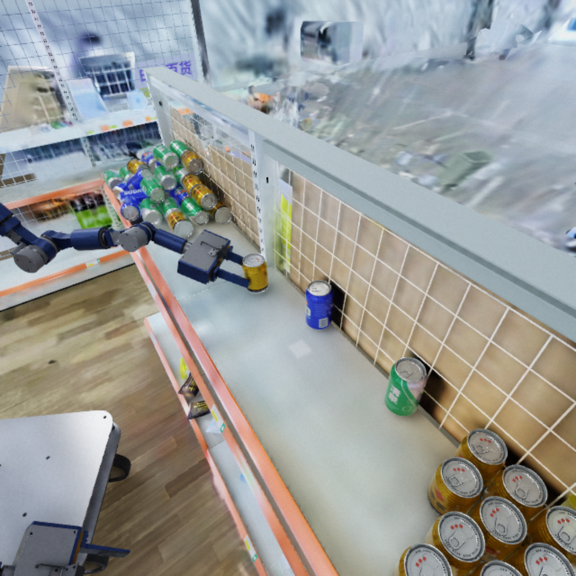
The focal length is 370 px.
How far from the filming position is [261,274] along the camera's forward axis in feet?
3.15

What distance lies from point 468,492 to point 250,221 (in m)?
0.92

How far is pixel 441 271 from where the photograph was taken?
1.955 feet

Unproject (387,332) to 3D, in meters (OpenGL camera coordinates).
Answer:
(0.208, -0.093, -0.765)

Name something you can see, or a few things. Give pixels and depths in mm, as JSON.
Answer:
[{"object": "gold can", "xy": [255, 265], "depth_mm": 951}, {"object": "standing green can", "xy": [408, 382], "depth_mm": 657}]

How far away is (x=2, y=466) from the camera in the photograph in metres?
1.25

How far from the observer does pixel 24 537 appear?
63.3 cm

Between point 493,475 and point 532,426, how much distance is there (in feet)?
0.35

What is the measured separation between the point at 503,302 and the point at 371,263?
0.876ft

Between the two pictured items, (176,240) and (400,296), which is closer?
(400,296)

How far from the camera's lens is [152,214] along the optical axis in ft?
4.22

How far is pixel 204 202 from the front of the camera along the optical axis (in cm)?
124.9

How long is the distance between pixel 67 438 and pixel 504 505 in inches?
54.48

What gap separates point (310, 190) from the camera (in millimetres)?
840

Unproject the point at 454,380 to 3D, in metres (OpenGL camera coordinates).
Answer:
(0.295, -0.163, -0.648)

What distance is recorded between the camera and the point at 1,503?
3.823ft

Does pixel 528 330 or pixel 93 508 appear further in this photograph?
pixel 93 508

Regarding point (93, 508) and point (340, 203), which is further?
point (93, 508)
